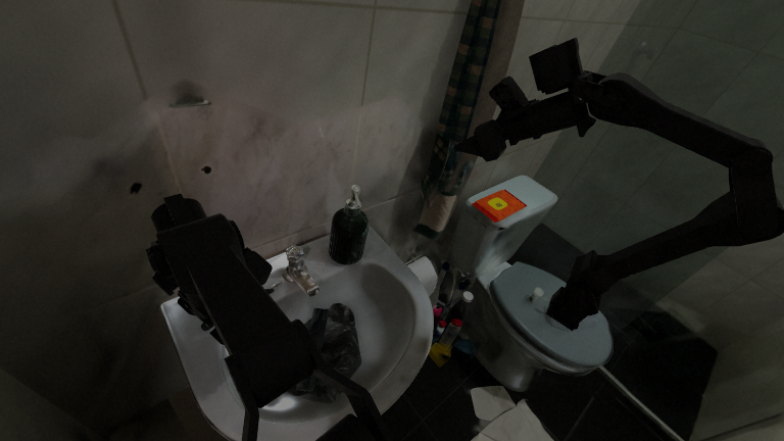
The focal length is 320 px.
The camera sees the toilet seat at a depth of 112.3 centimeters.
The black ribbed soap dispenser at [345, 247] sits 65.0 centimeters from the camera.
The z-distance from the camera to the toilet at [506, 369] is 134.5 centimeters.
